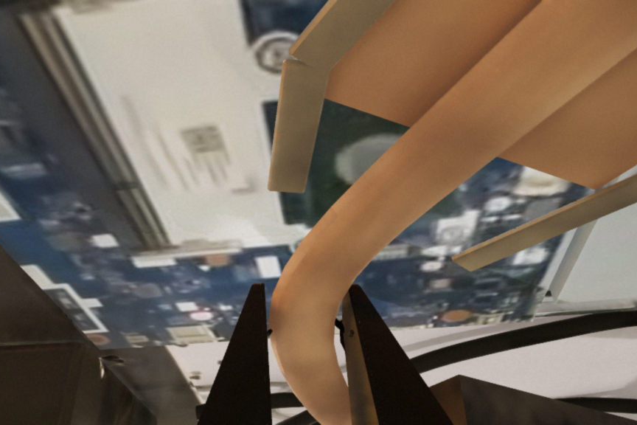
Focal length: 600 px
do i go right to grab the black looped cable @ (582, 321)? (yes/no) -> yes
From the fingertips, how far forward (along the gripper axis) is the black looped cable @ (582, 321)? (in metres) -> Around 0.08m forward.
